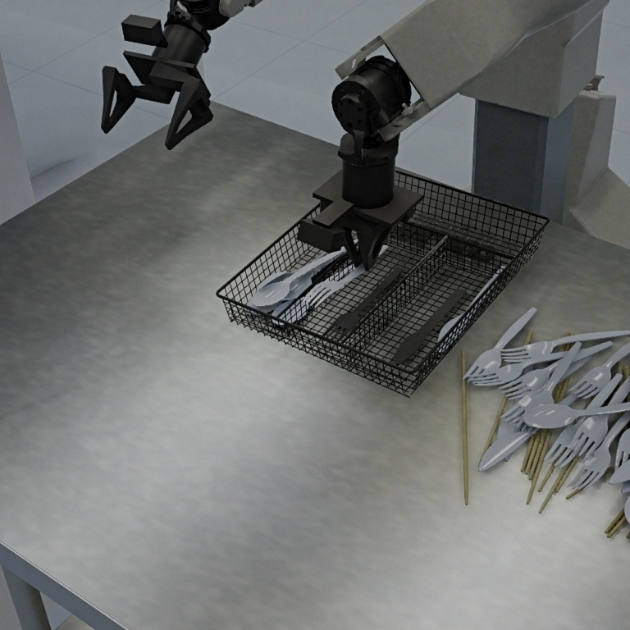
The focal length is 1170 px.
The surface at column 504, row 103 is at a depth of 174 cm.
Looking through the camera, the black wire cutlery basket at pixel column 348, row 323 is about 133 cm away.
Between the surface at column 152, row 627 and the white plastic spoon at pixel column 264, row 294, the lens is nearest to the surface at column 152, row 627.
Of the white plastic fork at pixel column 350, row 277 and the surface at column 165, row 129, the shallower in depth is the white plastic fork at pixel column 350, row 277.
